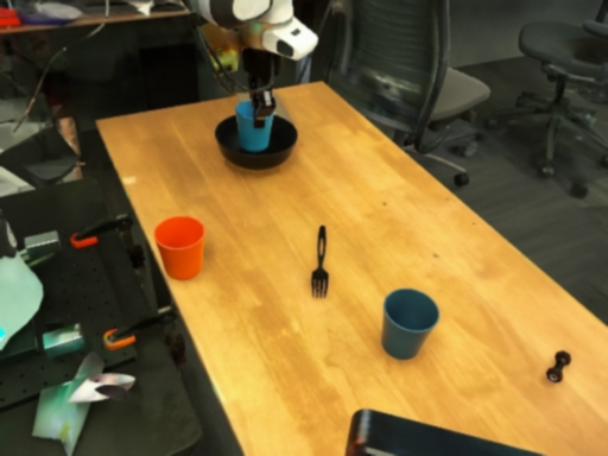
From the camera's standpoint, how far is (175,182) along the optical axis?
1026 mm

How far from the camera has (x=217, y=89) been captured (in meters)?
2.68

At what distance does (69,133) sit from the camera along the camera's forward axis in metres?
2.05

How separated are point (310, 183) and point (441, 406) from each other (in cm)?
52.1

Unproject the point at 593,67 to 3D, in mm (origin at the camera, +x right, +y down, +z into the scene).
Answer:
(1288, -717, 2289)

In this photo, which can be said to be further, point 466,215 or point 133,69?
point 133,69

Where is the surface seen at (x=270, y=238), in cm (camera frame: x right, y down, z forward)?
(-6.1, 1.8, 92.4)

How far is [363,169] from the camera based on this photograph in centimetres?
110.9

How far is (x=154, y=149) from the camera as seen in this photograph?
110.9cm

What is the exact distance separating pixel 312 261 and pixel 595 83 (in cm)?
198.6

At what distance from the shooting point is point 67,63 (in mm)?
2263

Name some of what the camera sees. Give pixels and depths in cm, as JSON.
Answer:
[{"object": "black utensil", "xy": [321, 271], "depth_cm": 85.2}, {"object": "office chair", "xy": [556, 48], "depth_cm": 235.7}, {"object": "orange cup", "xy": [188, 252], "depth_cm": 77.8}, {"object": "blue cup", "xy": [257, 143], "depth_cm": 103.7}, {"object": "dark teal cup", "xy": [399, 335], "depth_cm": 69.8}]

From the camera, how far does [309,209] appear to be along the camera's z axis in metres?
0.99

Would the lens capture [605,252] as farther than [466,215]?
Yes

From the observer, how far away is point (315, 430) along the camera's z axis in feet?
2.15

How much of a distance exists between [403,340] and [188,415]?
30.1 cm

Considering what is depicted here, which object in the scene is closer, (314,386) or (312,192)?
(314,386)

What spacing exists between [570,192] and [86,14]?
7.027ft
